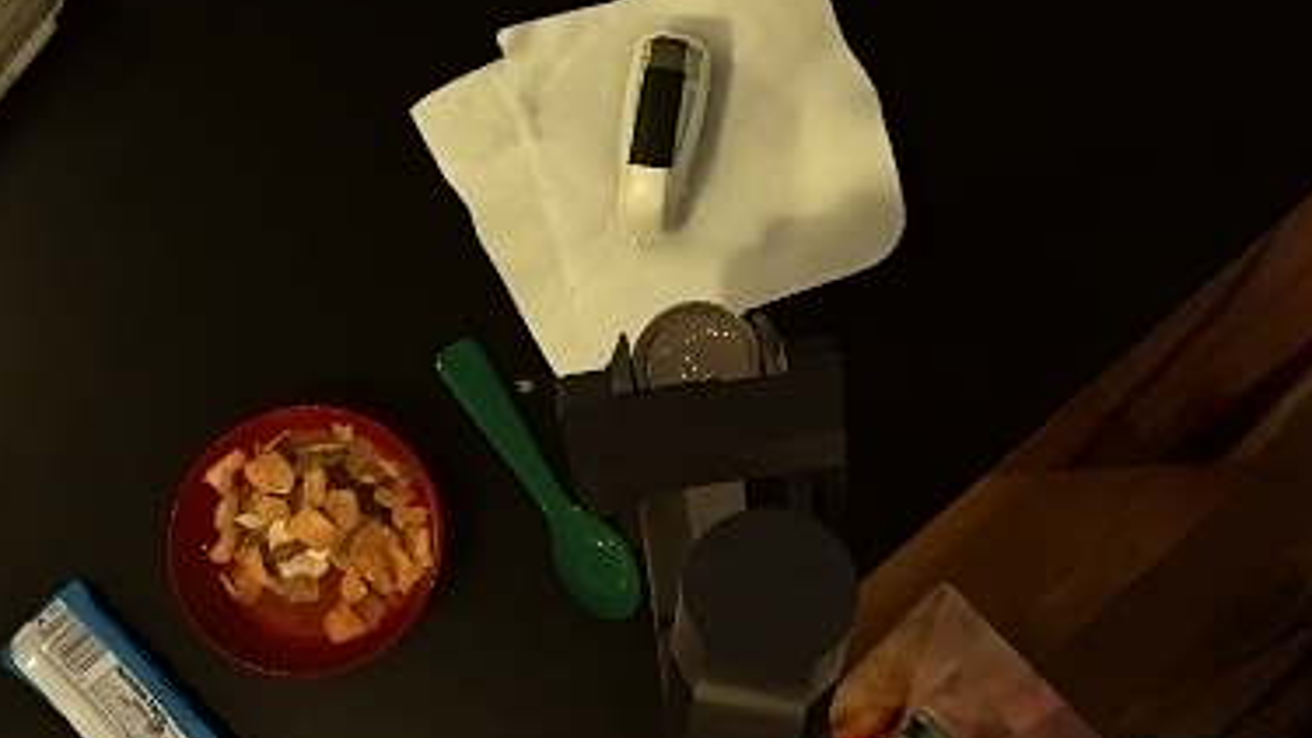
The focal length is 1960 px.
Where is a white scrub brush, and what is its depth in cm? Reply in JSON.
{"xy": [666, 71], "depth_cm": 90.7}
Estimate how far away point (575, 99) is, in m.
0.968
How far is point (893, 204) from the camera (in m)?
0.967
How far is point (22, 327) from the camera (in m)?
0.931
